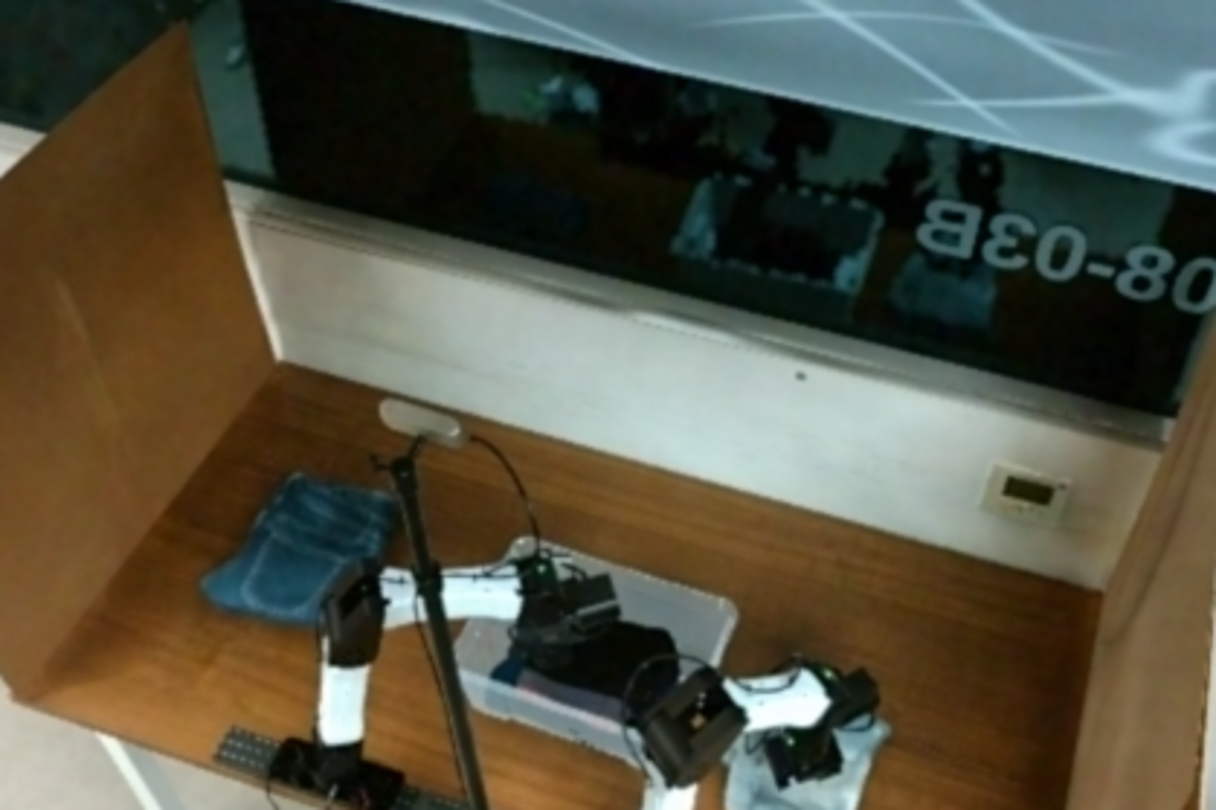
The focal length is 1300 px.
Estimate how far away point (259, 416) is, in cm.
246.3
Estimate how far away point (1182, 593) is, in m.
1.473
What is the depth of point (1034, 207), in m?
1.801
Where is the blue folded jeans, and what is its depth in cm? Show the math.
Pixel: (335, 532)
Opposite edges: (255, 615), (357, 487)
Size in the image = sqrt((357 - 255)**2 + (615 - 487)**2) = 164 px
Actual size ~ 28.7 cm
Depth = focal length * actual size / size in the image = 1300 * 28.7 / 164 = 227.5 cm
